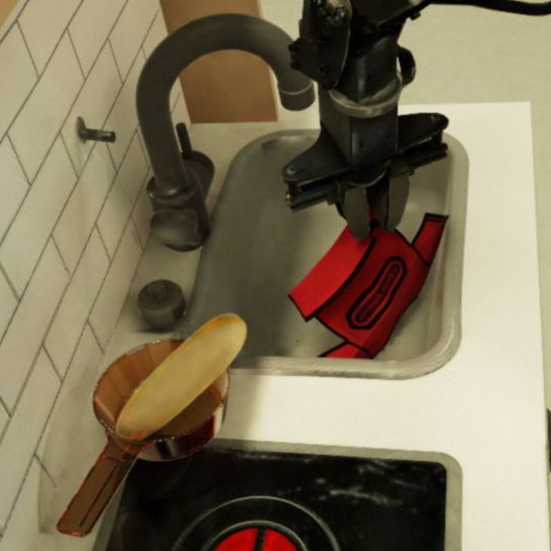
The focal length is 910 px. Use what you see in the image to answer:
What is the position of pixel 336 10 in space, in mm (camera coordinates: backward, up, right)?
(-428, 124, 28)

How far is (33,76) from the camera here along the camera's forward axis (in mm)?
496

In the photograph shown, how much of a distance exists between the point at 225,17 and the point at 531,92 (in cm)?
143.9

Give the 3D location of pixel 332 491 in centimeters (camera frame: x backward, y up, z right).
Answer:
(-50.0, -11.8, 3.1)

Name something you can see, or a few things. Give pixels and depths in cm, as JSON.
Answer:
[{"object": "dark sink plug", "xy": [160, 294], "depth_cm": 60.4}, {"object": "yellow oblong toy food", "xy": [187, 381], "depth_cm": 52.3}]

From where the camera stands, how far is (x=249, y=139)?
0.743m

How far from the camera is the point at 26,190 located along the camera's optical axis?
49.1 cm

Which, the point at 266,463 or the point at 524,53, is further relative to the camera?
the point at 524,53

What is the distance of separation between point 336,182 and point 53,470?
0.234 meters

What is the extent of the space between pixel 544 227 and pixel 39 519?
4.077 feet

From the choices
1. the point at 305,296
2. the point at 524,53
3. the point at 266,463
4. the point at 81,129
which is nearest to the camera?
the point at 266,463

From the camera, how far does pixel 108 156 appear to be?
1.966ft

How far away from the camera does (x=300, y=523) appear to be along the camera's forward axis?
489 mm

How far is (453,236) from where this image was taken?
62.2 centimetres

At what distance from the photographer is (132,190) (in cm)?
64.2

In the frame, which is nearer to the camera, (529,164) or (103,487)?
(103,487)

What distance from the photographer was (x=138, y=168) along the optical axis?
0.653 m

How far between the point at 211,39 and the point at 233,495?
0.264m
